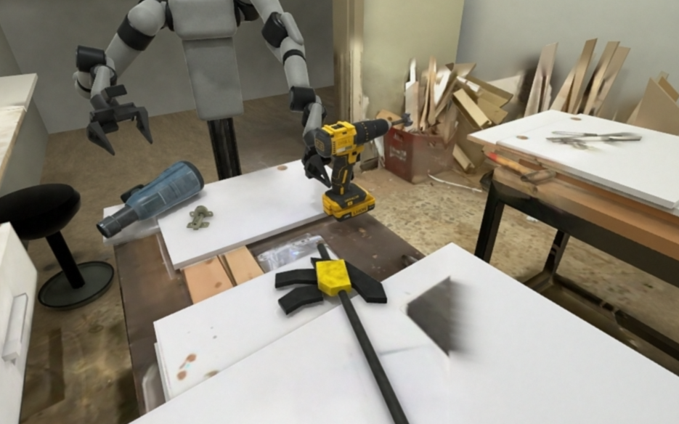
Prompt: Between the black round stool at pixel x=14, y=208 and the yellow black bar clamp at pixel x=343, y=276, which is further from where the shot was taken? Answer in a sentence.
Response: The black round stool is further.

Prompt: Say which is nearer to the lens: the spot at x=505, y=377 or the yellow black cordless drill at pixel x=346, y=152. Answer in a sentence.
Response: I'd say the spot at x=505, y=377.

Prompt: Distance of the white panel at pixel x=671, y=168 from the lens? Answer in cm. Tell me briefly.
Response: Roughly 95.9 centimetres.

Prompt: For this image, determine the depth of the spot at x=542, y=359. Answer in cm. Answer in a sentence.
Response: That's 51.7 centimetres.

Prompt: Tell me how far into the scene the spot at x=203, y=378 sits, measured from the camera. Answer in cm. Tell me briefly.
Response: Close to 50.6 centimetres.

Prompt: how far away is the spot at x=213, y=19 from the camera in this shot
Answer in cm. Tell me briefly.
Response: Roughly 113.4 centimetres.

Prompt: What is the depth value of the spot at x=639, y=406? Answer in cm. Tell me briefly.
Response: Close to 46.2 centimetres.

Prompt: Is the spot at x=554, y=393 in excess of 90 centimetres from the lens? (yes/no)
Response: No

